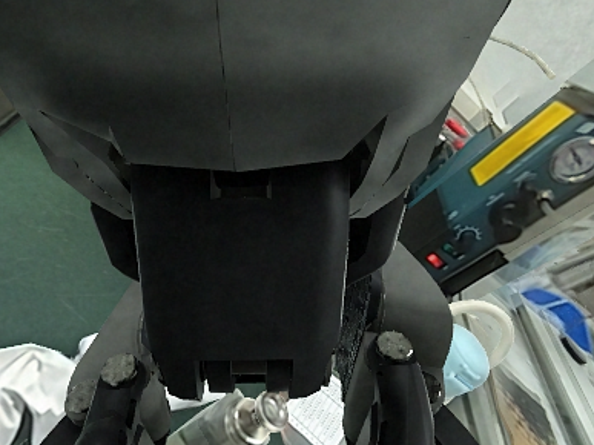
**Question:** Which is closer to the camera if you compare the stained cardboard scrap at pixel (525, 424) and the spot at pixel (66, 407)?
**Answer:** spot at pixel (66, 407)

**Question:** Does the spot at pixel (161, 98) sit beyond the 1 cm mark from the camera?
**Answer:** yes

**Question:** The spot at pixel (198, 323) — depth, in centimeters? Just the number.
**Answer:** 3.9

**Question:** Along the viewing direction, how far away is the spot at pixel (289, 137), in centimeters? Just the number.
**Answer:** 2.7

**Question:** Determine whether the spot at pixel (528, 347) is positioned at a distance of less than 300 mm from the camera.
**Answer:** no

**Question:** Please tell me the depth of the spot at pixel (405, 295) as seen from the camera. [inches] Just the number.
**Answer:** 3.4

